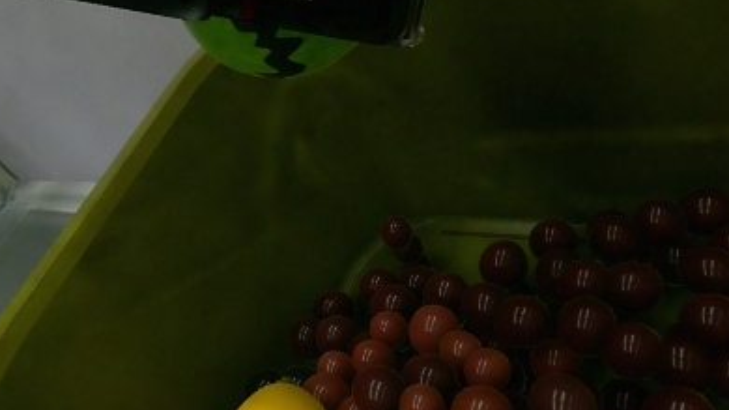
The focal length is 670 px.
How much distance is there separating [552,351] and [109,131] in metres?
0.389

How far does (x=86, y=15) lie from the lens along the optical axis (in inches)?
16.24

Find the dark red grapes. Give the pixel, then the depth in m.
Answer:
[589, 319], 0.269 m

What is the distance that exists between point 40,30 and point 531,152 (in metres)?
0.342

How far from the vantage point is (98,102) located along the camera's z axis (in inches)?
19.42

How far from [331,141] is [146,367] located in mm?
155

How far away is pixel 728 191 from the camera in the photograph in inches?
12.42

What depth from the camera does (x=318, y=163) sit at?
1.200ft

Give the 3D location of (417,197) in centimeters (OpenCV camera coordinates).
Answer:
(2.9, -0.4, 39.4)

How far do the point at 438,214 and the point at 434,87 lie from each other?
3.67 inches

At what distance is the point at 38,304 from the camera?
0.234m

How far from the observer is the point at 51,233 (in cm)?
56.9

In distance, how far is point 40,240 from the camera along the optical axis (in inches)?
22.39

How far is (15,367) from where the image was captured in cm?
22.6

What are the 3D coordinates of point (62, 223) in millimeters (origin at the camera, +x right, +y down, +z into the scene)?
(-274, 17, 572)

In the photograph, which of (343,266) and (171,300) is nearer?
(171,300)
